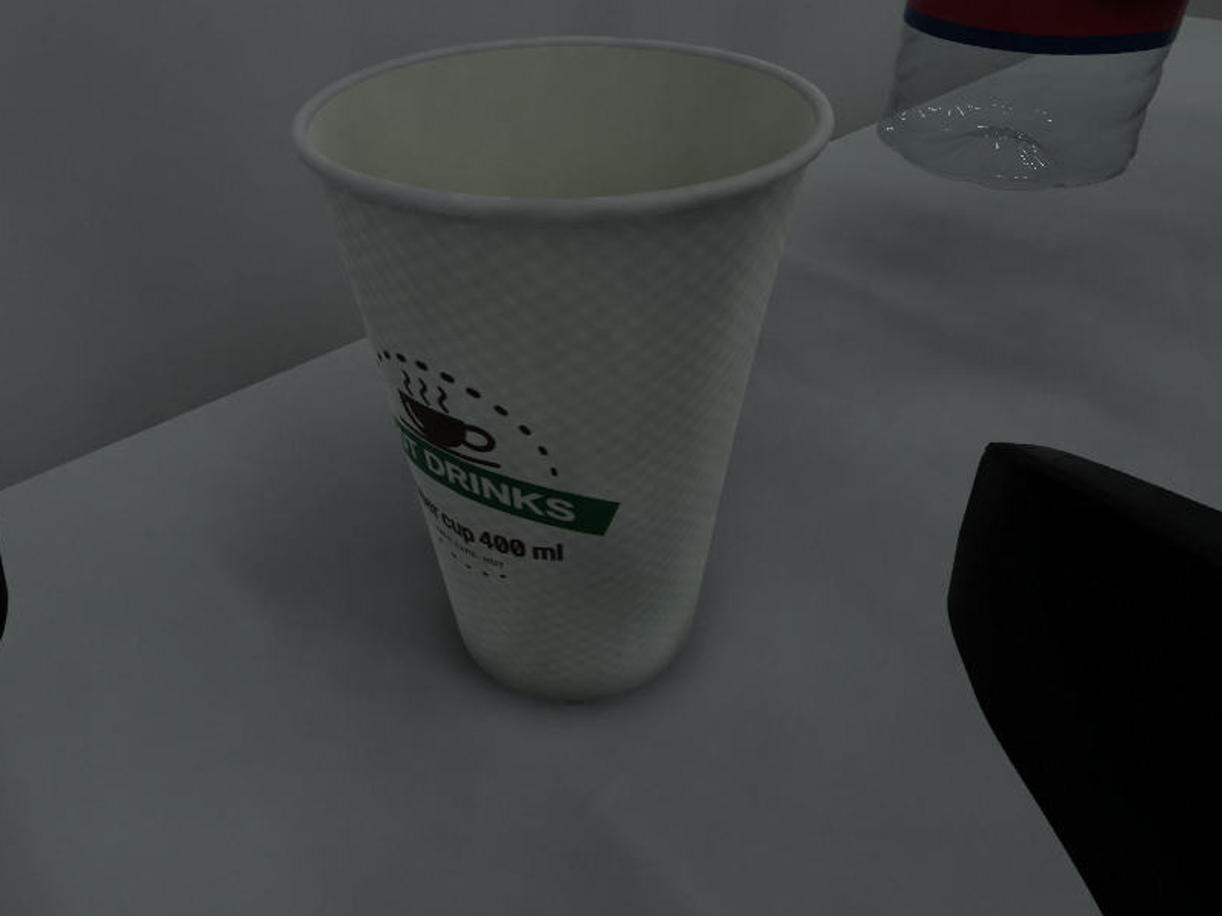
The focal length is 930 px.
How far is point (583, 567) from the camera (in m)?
0.172
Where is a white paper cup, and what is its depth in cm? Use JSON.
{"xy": [523, 409], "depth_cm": 14.7}
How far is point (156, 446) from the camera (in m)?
0.287
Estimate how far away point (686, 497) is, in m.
0.170
